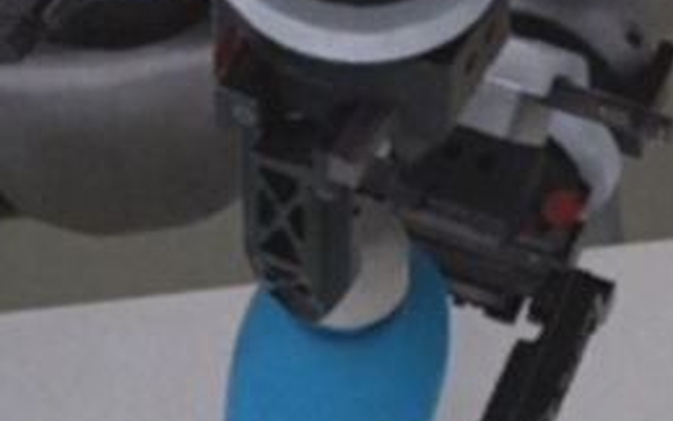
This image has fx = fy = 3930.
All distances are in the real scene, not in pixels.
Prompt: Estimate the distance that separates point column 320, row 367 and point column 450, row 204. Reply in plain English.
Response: Going straight from point column 320, row 367 to point column 450, row 204 covers 9.0 centimetres.

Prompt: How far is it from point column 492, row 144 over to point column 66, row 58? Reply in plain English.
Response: In the real scene, point column 492, row 144 and point column 66, row 58 are separated by 23.1 centimetres, point to point.

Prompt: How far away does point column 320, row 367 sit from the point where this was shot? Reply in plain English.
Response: The camera sees point column 320, row 367 at a depth of 99.3 centimetres.

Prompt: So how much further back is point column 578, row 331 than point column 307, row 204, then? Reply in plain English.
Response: From the camera, point column 578, row 331 is more distant than point column 307, row 204 by 16.6 centimetres.

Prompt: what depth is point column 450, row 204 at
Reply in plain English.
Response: The camera sees point column 450, row 204 at a depth of 106.5 centimetres.

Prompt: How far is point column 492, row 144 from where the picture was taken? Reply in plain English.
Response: From the lens, point column 492, row 144 is about 107.2 centimetres away.

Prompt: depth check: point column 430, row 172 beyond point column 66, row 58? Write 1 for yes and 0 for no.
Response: 0

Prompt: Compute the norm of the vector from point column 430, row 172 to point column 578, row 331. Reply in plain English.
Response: Going straight from point column 430, row 172 to point column 578, row 331 covers 5.9 centimetres.

